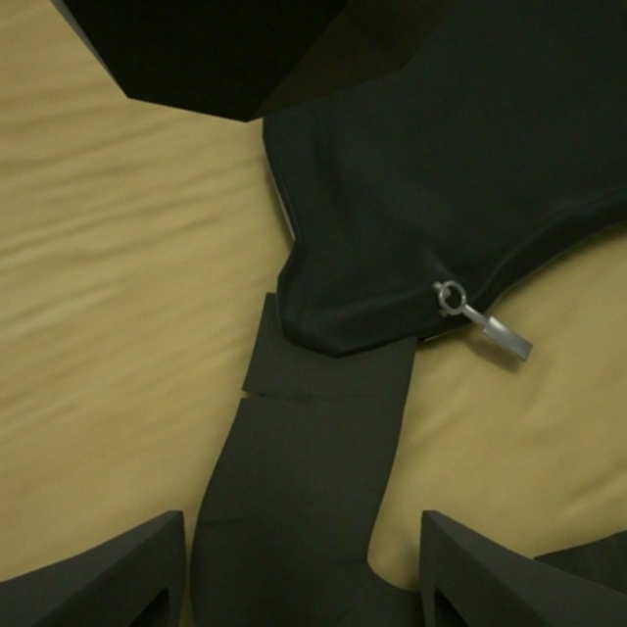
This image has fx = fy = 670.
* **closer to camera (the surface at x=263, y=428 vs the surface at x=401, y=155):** the surface at x=263, y=428
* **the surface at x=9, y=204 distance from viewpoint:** 18.6 centimeters
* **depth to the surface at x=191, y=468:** 15.3 centimeters
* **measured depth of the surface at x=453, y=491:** 15.2 centimeters
